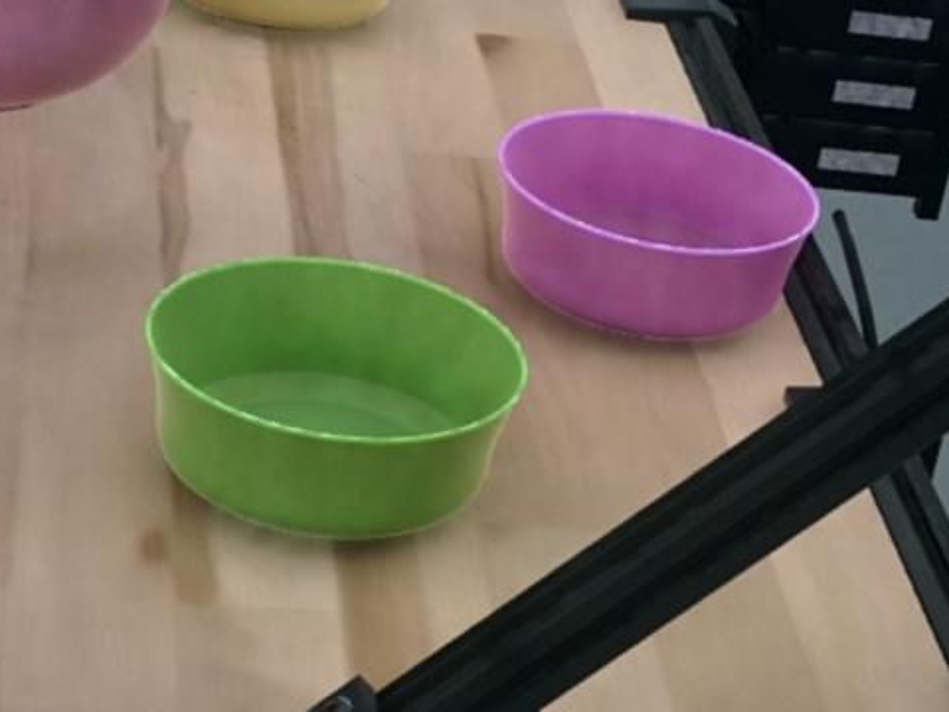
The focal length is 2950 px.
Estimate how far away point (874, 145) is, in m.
1.597
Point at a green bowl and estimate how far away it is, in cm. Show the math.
Location: (261, 355)
Edges: (154, 373), (504, 423)
Apparent span = sqrt((504 - 154)^2 + (423 - 373)^2) = 354 px
Real span: about 10.5 cm
Distance from the camera = focal length * real span / apparent span = 2950 * 10.5 / 354 = 87.5 cm
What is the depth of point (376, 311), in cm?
96.0
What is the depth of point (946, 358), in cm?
67.7
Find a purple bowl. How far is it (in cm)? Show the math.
Location: (671, 198)
Edges: (502, 189), (792, 262)
Apparent span = sqrt((792 - 502)^2 + (262 - 189)^2) = 299 px
Real span: about 10.6 cm
Distance from the camera = focal length * real span / apparent span = 2950 * 10.6 / 299 = 104.6 cm
